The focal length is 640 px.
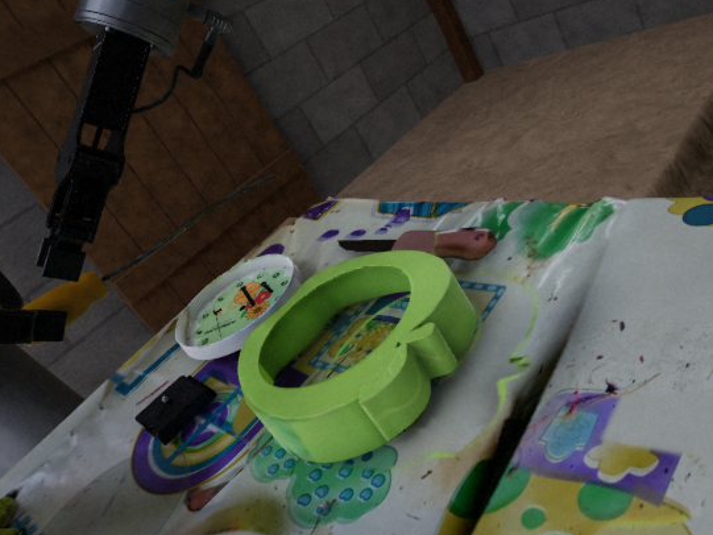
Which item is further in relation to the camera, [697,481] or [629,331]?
[629,331]

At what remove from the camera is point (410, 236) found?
1.845 feet

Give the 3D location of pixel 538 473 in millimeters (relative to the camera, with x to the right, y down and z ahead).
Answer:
(92, 104, 318)

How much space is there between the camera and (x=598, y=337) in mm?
366

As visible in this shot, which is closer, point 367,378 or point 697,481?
point 697,481

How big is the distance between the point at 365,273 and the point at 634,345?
0.24 meters

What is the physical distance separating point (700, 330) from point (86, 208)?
1.170 ft

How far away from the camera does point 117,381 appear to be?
2.150 ft

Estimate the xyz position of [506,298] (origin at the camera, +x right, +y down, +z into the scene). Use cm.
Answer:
(10.8, 2.2, 44.9)

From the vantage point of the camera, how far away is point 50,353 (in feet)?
7.17

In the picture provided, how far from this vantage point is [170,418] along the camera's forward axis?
0.53 m

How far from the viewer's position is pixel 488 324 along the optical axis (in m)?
0.44

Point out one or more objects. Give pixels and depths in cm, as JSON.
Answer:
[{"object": "pink handled knife", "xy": [480, 245], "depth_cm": 49.6}, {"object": "black clock movement", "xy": [154, 417], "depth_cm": 54.5}, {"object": "orange handled screwdriver", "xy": [77, 306], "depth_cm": 43.8}]

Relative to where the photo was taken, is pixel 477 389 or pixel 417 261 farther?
pixel 417 261

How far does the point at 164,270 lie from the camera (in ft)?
7.67

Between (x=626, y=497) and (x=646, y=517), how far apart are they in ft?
0.05

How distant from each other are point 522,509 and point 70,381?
2.15 meters

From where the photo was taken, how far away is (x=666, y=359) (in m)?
0.32
